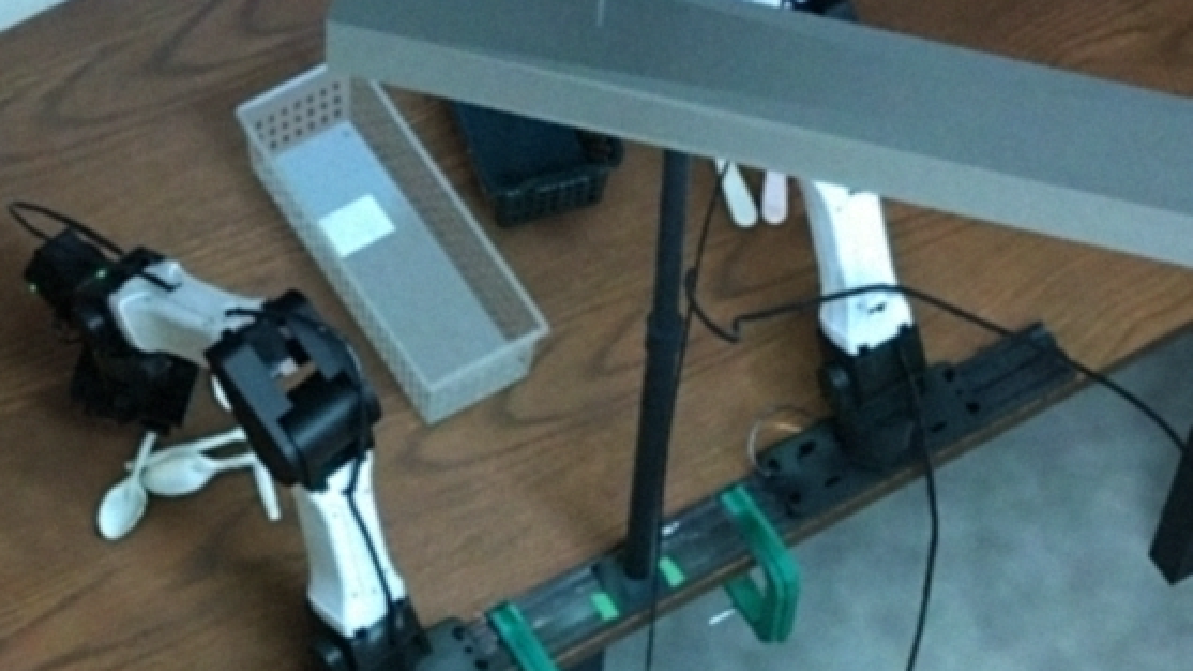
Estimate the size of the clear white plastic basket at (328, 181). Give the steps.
Real span ≈ 34.2 cm
Edges: (287, 81), (497, 389)
Apparent span = √((497 − 287)² + (389 − 81)²) = 373 px
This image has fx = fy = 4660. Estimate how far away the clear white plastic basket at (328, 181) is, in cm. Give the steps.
Distance = focal length × real span / apparent span = 4660 × 34.2 / 373 = 427.3 cm
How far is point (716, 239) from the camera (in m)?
4.186
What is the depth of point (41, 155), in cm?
420.2
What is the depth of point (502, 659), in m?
3.970
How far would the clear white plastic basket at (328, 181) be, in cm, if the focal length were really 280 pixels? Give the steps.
Distance = focal length × real span / apparent span = 280 × 34.2 / 373 = 25.7 cm
